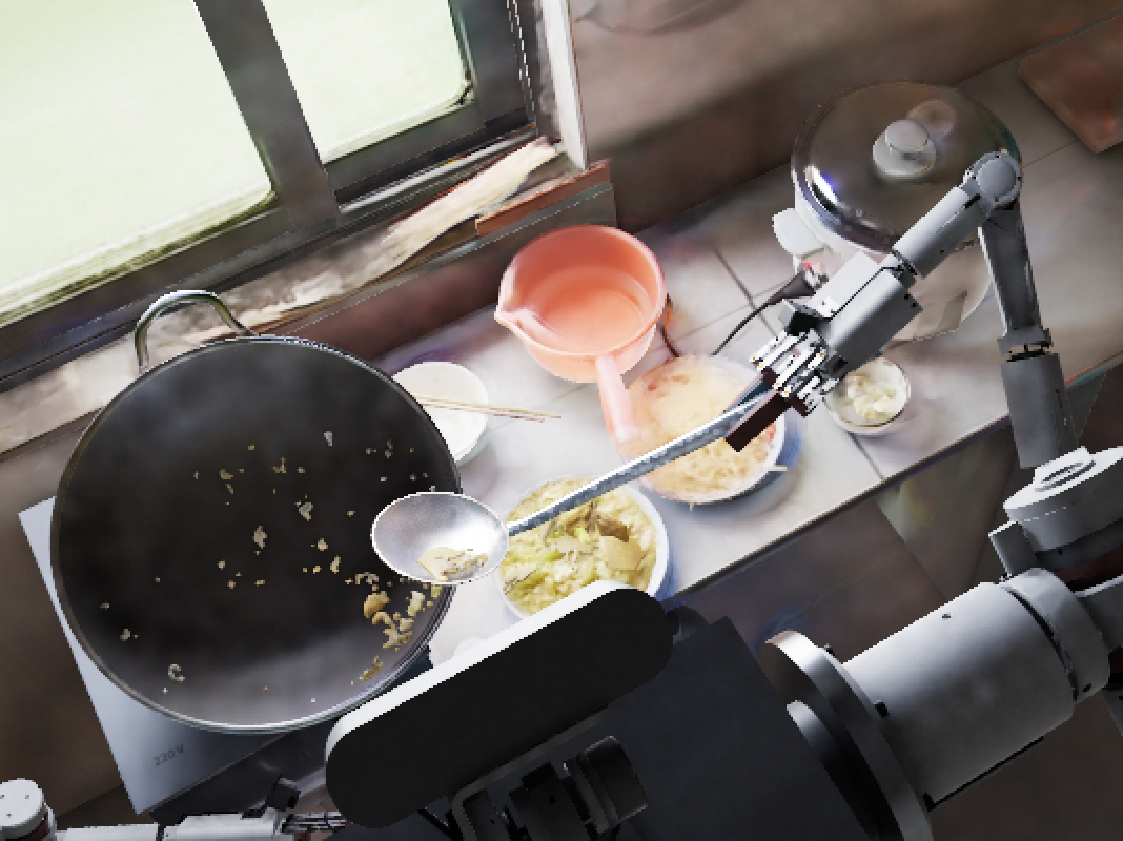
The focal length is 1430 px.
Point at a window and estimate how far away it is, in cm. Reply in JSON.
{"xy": [93, 354], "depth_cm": 151.9}
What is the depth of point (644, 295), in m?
1.67
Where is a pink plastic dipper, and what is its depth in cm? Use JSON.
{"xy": [570, 312], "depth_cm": 168.7}
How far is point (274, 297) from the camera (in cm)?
155.2
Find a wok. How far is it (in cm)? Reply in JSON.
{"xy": [308, 446], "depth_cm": 137.5}
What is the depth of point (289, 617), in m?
1.37
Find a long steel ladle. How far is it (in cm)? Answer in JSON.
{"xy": [438, 520], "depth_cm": 125.6}
